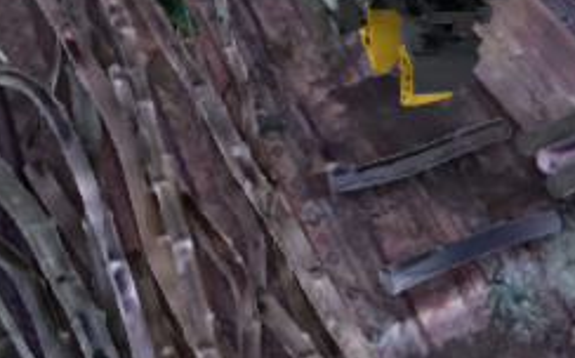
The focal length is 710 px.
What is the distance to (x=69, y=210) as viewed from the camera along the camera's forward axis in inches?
23.42

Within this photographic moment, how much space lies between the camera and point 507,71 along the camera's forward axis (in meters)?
0.703

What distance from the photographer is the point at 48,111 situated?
60.4 cm

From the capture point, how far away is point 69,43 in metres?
0.635

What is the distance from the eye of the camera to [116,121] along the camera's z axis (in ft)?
1.918

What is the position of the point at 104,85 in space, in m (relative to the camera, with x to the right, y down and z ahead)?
(-0.147, -0.076, 0.606)

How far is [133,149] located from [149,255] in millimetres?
85

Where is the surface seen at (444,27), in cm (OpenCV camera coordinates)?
(11.2, -10.8, 50.0)

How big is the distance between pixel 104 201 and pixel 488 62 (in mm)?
393

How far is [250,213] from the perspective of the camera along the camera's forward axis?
602 millimetres

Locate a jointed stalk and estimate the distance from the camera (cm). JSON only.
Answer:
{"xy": [74, 151], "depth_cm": 58.2}

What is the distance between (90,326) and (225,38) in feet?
1.079

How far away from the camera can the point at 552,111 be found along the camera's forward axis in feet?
2.227

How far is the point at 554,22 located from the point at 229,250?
453 mm

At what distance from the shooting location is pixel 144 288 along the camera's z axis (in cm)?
53.5
